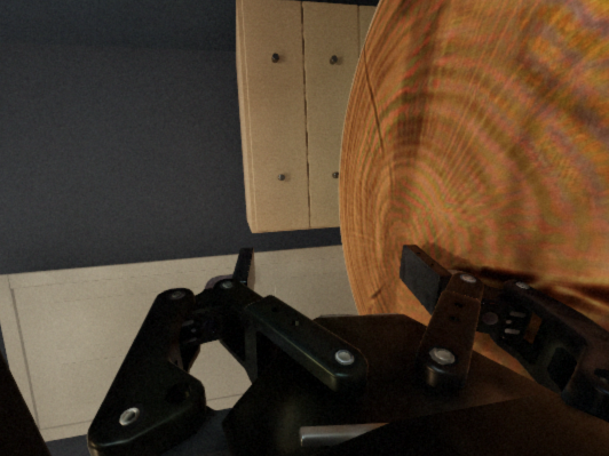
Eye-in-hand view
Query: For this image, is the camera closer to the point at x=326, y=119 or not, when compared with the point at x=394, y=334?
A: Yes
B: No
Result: B
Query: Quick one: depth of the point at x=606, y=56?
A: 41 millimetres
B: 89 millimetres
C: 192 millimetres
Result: B
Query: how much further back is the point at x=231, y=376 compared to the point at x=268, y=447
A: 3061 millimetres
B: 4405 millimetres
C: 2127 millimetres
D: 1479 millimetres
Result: D
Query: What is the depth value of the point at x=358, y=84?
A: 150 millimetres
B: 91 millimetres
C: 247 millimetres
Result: C
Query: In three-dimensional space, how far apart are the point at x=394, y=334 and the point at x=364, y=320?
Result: 10 millimetres
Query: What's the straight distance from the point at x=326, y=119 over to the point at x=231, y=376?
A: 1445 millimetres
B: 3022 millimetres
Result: A
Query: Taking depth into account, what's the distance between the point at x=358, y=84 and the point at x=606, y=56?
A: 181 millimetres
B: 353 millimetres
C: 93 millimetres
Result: A
